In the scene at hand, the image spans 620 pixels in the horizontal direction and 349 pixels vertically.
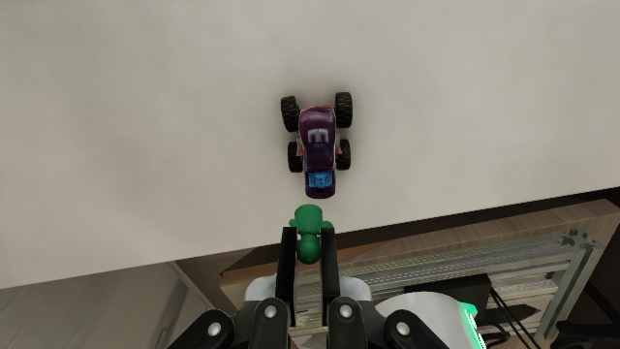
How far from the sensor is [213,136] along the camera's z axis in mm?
237

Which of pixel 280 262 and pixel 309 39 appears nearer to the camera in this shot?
pixel 280 262

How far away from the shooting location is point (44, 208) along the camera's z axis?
287mm

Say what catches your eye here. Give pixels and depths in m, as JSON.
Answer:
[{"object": "toy car", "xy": [321, 151], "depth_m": 0.192}]

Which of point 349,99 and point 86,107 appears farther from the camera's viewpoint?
point 86,107

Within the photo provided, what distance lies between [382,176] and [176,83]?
0.20 m

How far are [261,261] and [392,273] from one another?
0.23 meters

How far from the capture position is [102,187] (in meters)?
0.27

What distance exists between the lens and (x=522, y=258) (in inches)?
14.59

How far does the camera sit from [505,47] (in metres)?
0.20

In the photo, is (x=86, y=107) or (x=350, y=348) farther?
(x=86, y=107)

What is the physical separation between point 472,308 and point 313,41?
0.43m

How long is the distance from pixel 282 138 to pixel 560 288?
483 millimetres

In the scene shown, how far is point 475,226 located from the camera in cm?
41.4

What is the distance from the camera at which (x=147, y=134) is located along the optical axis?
0.24 meters

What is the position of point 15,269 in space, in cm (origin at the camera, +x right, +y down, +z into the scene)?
(-38.3, 12.3, 34.9)

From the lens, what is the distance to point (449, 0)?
0.18 metres

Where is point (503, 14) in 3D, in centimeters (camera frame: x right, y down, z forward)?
(13.3, -11.0, 18.4)
